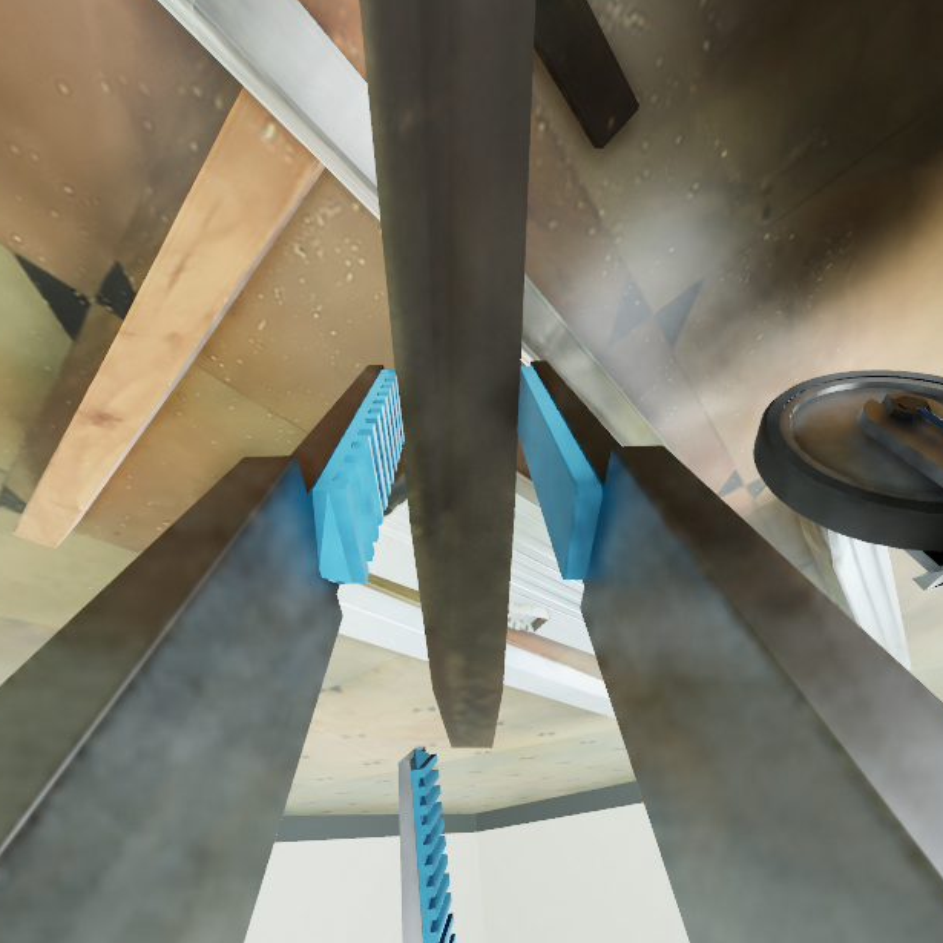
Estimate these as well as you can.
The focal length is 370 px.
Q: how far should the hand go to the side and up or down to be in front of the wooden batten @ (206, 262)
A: You point straight at the wooden batten @ (206, 262) after moving 155 mm to the left and 20 mm up.
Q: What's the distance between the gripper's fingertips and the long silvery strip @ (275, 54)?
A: From the end effector fingertips to the long silvery strip @ (275, 54) it is 198 mm.
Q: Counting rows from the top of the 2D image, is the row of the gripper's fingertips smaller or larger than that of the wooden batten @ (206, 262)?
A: The row number is larger for the gripper's fingertips.
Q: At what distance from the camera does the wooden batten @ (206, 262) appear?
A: From where the picture was taken, the wooden batten @ (206, 262) is about 229 mm away.
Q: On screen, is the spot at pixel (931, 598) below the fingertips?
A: Yes.
